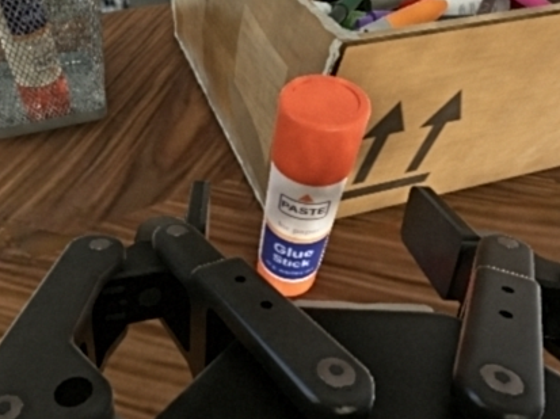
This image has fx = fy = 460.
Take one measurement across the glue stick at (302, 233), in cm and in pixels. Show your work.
Physical size ≈ 2.5 cm
Opposite edges: (263, 225), (326, 238)
Size in pixels = √((326 − 263)² + (238 − 225)²) = 64 px
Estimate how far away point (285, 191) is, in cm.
15.5
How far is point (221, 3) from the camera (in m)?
0.232
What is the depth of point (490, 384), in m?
0.068
